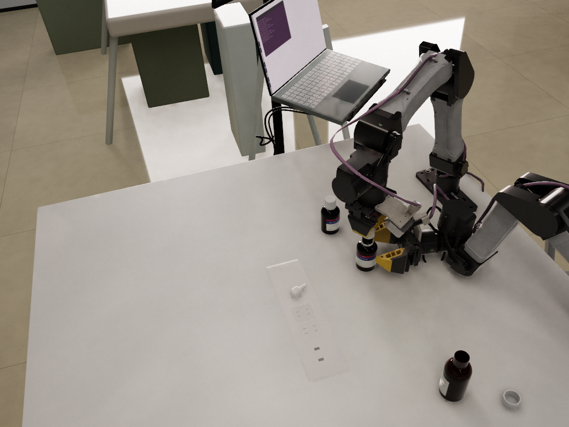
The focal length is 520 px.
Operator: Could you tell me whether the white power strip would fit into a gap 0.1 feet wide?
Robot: Nope.
